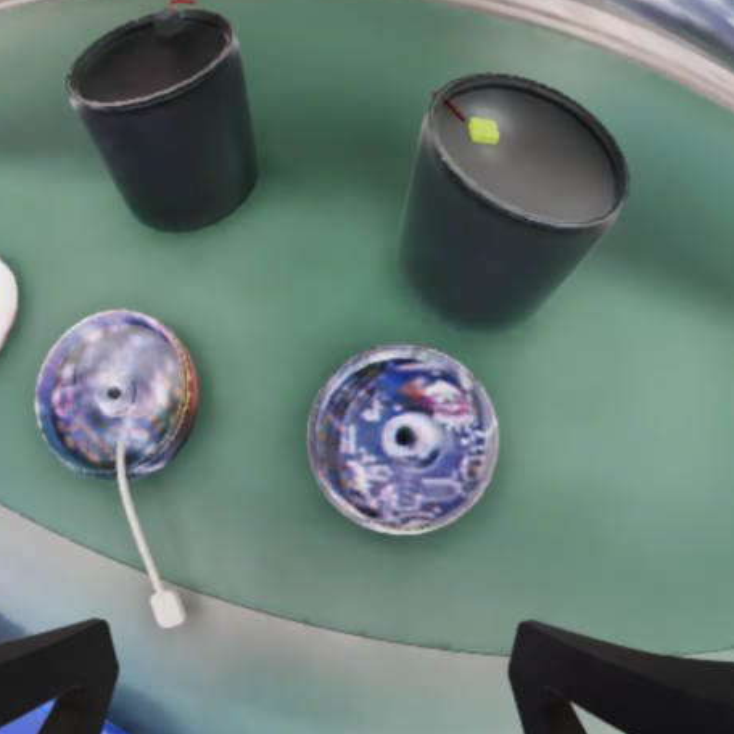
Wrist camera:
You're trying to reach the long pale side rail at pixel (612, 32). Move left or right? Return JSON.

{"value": "right"}

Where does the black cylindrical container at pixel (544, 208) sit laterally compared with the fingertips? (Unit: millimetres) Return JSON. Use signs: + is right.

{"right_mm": 62}

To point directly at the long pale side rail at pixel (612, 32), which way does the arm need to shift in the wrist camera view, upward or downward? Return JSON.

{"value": "up"}

